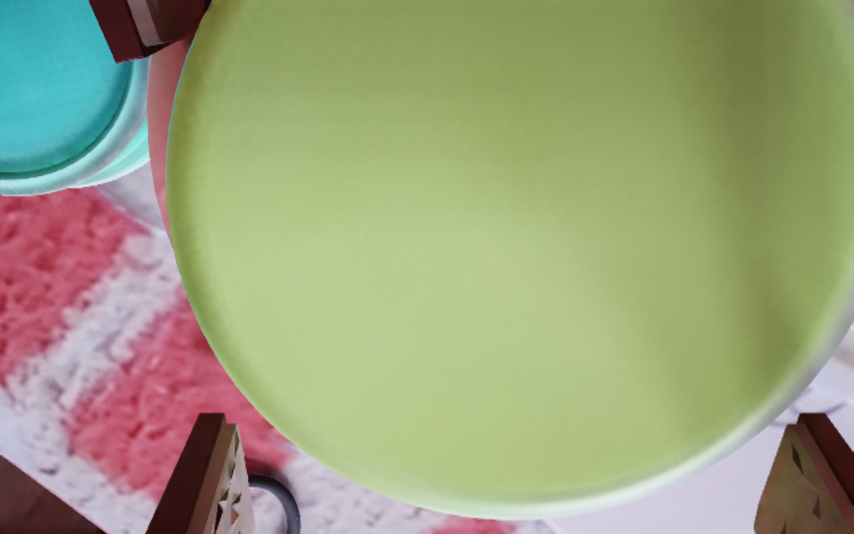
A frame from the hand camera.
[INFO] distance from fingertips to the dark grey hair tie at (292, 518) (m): 0.164
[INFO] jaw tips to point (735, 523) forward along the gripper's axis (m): 0.094
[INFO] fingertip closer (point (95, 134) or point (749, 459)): point (95, 134)
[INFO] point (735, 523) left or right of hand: right
